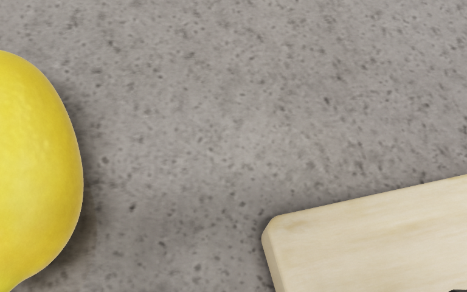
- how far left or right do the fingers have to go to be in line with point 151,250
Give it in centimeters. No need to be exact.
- Left by 3 centimeters.
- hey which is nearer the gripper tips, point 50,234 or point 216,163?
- Point 50,234.
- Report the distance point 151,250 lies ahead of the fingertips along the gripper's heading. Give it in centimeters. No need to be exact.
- 9 centimeters.
